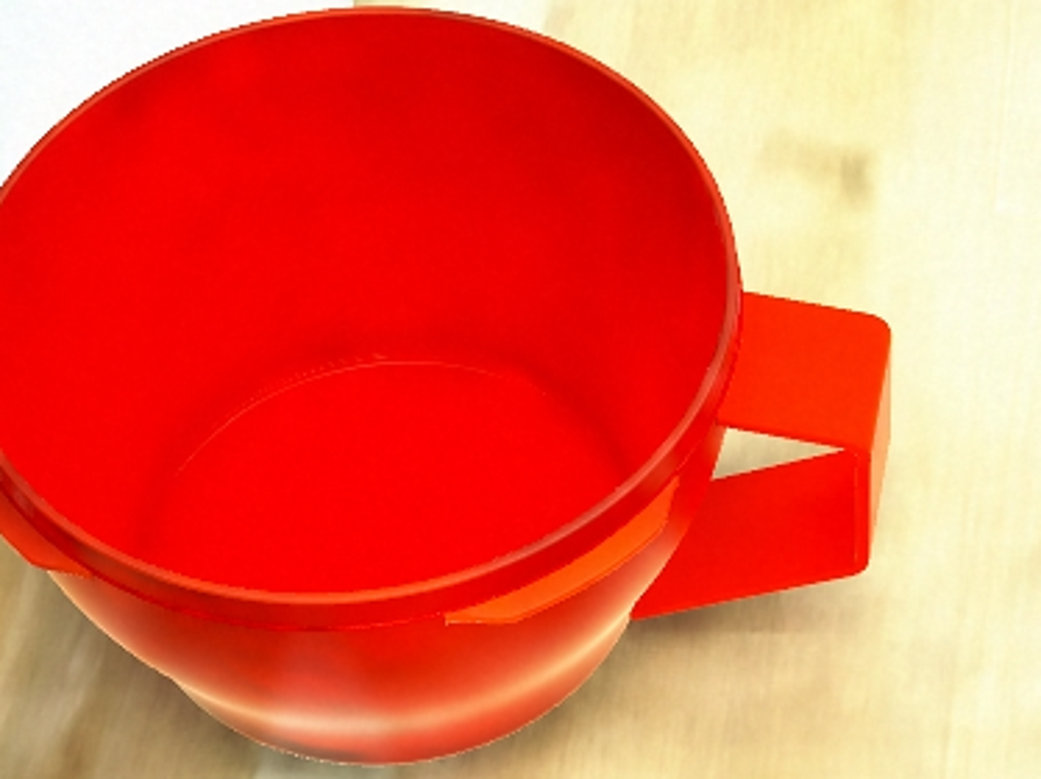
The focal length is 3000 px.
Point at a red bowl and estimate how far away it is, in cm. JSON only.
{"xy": [371, 410], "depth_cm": 60.6}
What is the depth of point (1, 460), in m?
0.501
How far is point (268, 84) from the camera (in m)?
0.573
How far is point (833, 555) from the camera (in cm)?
54.8
